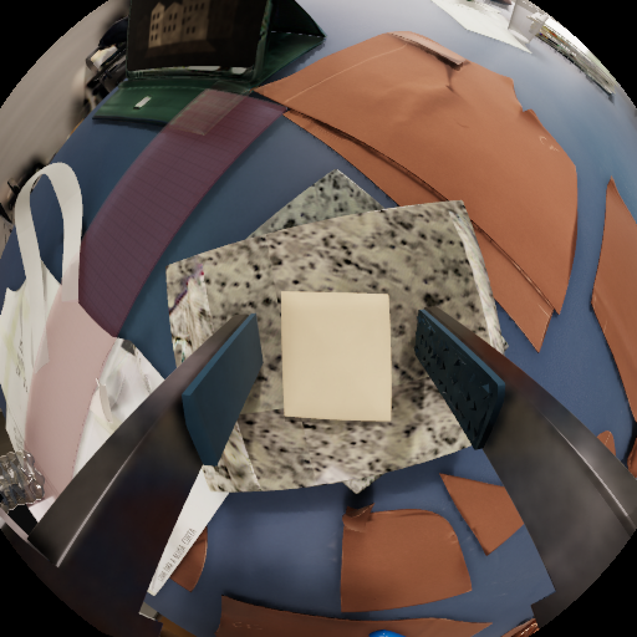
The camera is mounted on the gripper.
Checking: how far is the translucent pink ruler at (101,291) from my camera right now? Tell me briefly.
Somewhere near 14.9 cm.
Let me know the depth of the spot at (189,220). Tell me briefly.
15.8 cm.
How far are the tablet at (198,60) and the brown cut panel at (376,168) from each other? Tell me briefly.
Just about 22.6 cm.
